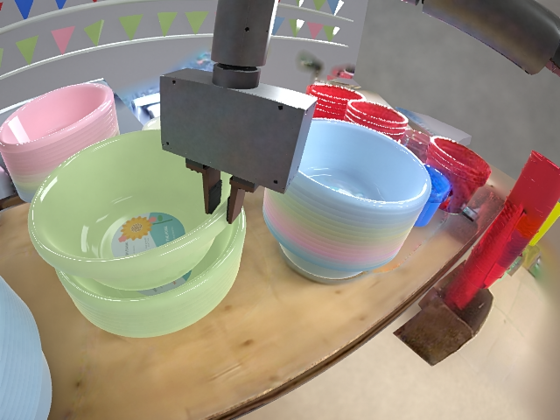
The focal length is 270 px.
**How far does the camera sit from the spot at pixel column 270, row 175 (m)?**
0.234 m

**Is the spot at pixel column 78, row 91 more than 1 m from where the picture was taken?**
no

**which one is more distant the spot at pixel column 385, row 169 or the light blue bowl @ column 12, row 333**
the spot at pixel column 385, row 169

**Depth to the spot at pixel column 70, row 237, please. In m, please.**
0.339 m

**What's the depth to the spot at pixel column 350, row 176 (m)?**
0.654 m

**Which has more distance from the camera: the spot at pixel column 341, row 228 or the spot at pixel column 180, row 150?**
the spot at pixel column 341, row 228

